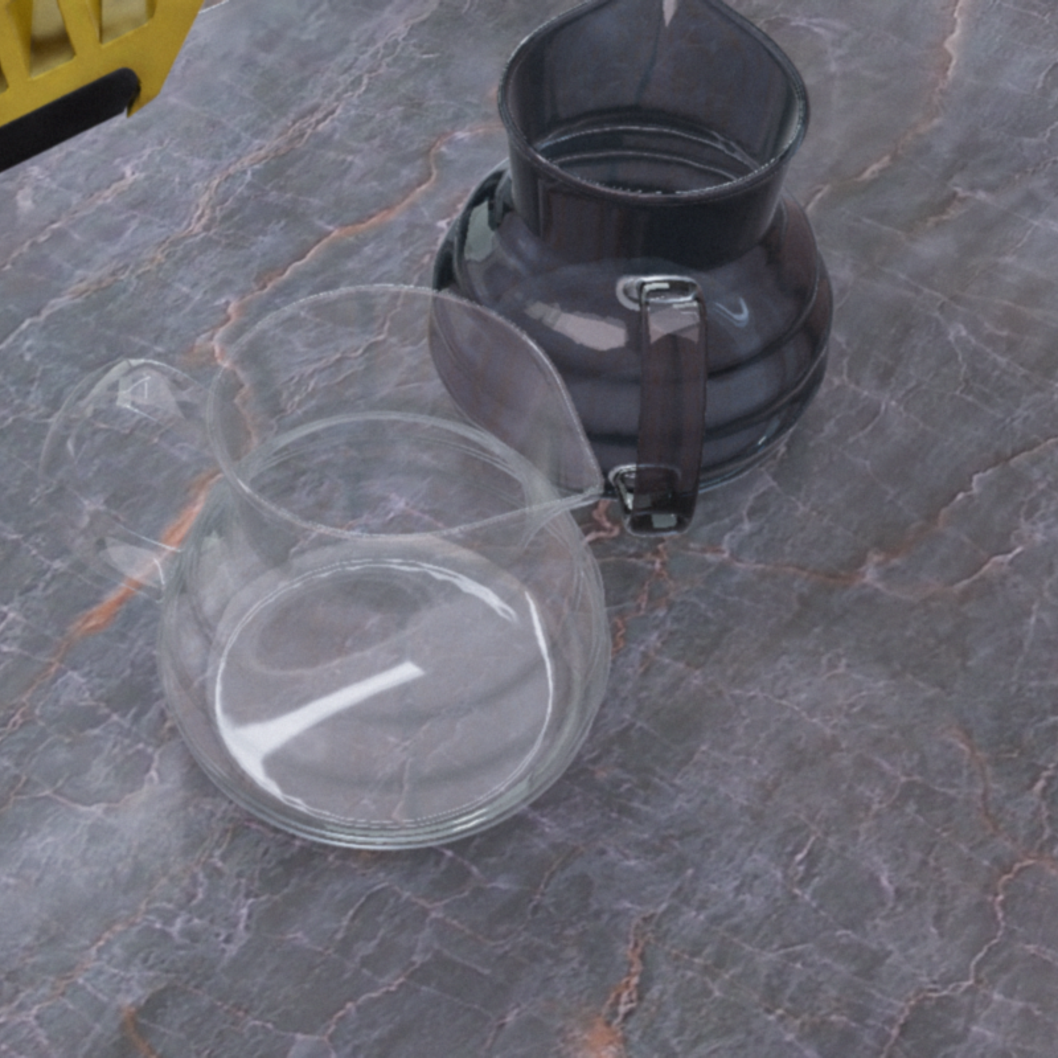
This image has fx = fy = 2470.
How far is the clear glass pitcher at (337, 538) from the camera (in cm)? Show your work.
Real size ~ 12.2 cm
Endpoints: (265, 317), (438, 844)
Size in the image = sqrt((438 - 265)**2 + (844 - 317)**2) = 555 px
Distance = focal length * real size / size in the image = 2470 * 12.2 / 555 = 54.3 cm
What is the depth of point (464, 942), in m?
0.55
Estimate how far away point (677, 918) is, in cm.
55.1
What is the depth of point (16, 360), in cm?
66.7
